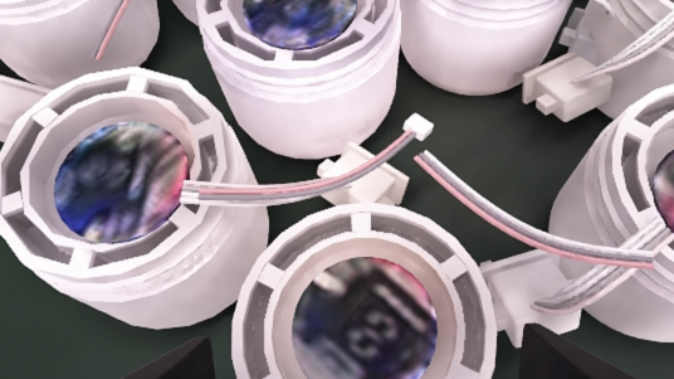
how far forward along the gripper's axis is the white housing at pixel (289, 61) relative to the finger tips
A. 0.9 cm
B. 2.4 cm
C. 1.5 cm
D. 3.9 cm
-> D
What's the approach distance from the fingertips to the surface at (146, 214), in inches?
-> 0.4 in
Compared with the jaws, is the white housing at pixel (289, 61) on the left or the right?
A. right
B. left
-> B
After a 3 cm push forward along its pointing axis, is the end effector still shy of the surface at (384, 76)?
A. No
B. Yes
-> B
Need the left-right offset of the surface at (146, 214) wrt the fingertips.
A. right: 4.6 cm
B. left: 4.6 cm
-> B
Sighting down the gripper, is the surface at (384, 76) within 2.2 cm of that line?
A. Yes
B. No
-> B
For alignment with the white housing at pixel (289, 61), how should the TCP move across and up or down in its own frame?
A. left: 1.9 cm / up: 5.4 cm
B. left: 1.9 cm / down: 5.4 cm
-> A
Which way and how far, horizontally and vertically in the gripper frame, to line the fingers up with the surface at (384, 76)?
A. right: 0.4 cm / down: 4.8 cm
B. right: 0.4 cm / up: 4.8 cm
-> B
